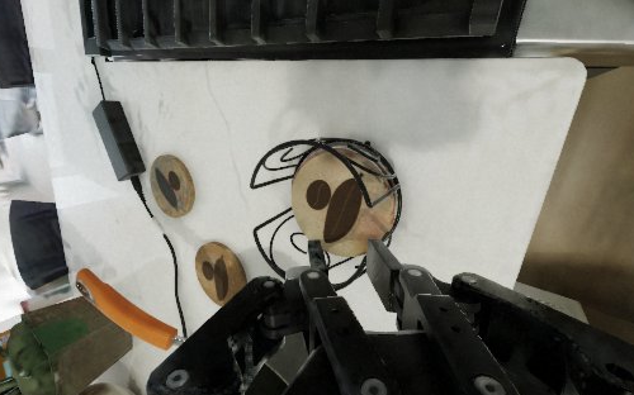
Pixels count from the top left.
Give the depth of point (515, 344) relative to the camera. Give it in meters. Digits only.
0.109
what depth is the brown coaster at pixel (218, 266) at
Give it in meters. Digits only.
0.405
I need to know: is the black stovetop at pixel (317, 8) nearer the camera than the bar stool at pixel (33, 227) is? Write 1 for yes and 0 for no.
1
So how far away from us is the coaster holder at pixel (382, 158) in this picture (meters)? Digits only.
0.262
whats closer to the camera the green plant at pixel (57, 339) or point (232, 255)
point (232, 255)
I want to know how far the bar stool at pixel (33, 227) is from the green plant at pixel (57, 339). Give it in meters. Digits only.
0.486
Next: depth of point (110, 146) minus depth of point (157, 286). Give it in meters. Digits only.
-0.085
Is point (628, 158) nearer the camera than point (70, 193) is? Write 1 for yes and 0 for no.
0
